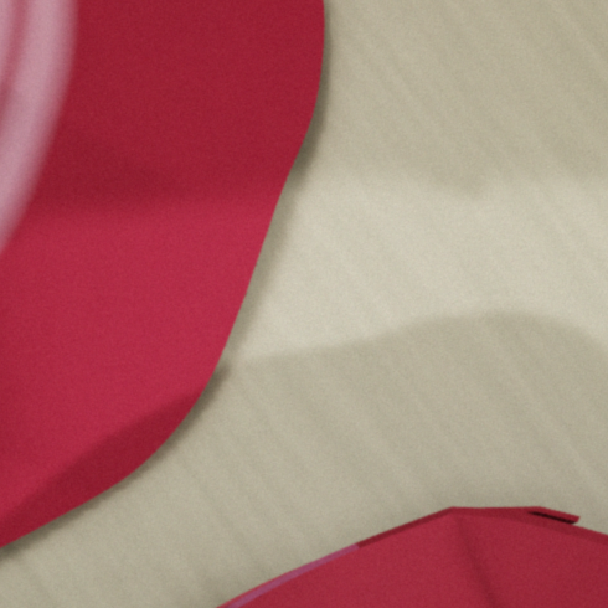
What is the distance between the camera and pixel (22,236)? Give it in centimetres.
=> approximately 12.9 cm
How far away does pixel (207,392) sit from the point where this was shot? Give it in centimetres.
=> approximately 14.0 cm
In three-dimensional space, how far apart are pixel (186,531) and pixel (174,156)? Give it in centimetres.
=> approximately 5.5 cm
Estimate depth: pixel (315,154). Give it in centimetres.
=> approximately 14.0 cm
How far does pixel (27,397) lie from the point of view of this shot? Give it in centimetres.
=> approximately 13.4 cm
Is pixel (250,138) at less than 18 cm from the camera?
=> yes
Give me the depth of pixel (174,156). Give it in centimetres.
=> approximately 13.1 cm
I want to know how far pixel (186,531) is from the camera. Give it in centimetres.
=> approximately 14.0 cm
